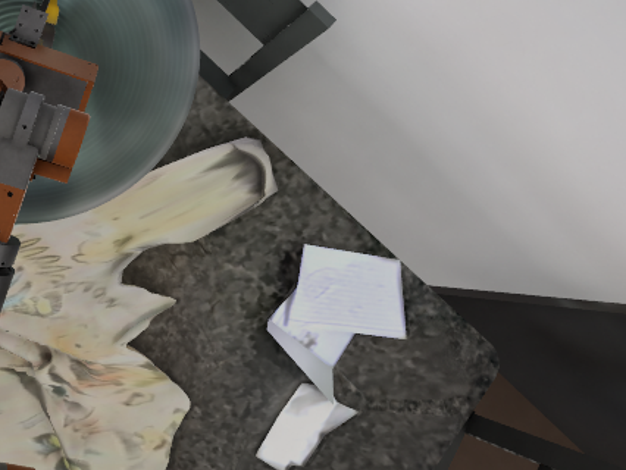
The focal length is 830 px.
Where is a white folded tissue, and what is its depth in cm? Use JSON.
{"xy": [301, 414], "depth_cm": 110.8}
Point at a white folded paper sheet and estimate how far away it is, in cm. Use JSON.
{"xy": [318, 342], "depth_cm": 113.3}
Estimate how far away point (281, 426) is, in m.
1.10
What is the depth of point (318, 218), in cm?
116.1
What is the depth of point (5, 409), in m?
0.99
